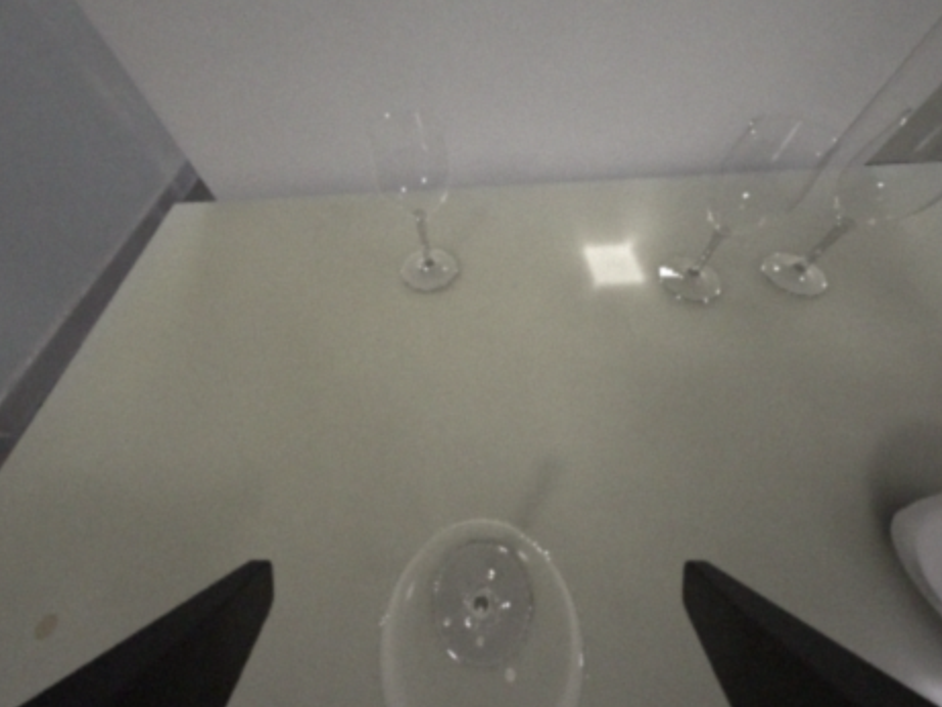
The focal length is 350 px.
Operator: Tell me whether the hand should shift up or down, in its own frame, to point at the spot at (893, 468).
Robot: In the gripper frame, the vertical direction toward the spot at (893, 468) is down.
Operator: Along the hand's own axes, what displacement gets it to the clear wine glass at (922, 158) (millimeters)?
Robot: Using the gripper's own axes, the move from the fingertips to the clear wine glass at (922, 158) is 282 millimeters right, 144 millimeters up and 161 millimeters forward.
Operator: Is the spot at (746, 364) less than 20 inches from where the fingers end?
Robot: Yes
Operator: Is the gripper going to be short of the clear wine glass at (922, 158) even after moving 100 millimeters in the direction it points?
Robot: Yes
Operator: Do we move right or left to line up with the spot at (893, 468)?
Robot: The spot at (893, 468) lies to the gripper's right.
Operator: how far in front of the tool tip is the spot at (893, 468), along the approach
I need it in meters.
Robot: In the pointing direction, the distance still to close between the jaws and the spot at (893, 468) is 0.156 meters.
